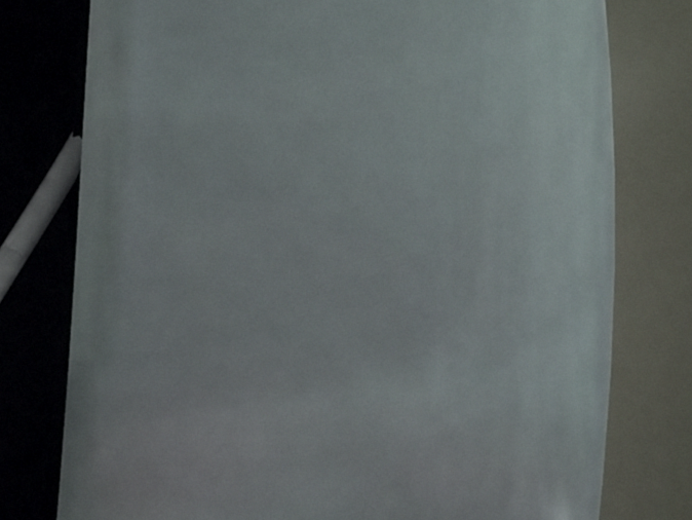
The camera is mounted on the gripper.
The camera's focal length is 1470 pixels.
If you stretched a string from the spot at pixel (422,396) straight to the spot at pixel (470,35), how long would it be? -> about 52 millimetres
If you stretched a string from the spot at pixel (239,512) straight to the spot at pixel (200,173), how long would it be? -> about 46 millimetres
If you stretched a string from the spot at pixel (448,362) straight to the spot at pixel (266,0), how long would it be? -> about 58 millimetres
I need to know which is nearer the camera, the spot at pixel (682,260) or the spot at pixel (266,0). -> the spot at pixel (266,0)
